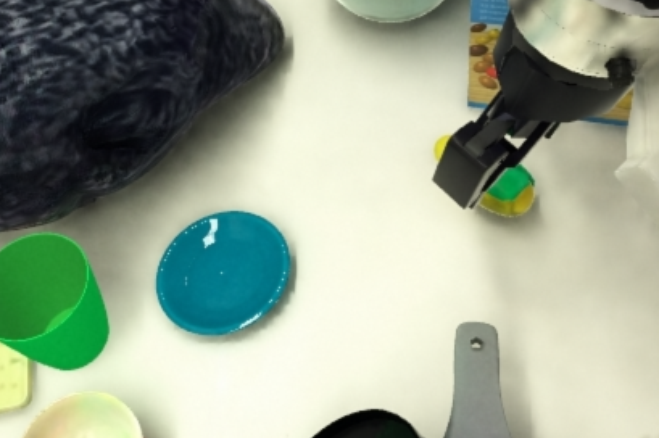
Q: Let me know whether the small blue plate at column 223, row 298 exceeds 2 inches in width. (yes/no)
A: yes
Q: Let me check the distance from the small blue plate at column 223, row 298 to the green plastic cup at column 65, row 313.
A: 4.6 inches
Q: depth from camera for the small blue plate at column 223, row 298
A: 22.6 inches
